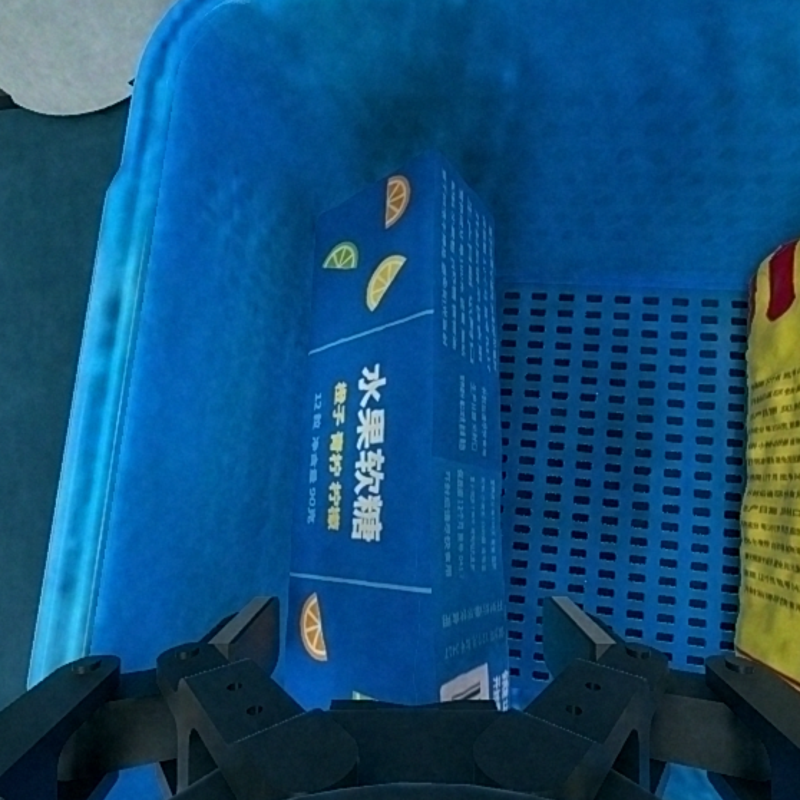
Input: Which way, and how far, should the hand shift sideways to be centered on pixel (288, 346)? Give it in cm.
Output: left by 4.6 centimeters
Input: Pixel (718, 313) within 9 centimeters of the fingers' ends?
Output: no
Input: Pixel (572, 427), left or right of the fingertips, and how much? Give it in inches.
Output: right by 2.8 inches
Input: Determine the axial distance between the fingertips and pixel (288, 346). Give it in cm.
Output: 1.7 centimeters
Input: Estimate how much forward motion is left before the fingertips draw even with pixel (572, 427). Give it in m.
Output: 0.044 meters
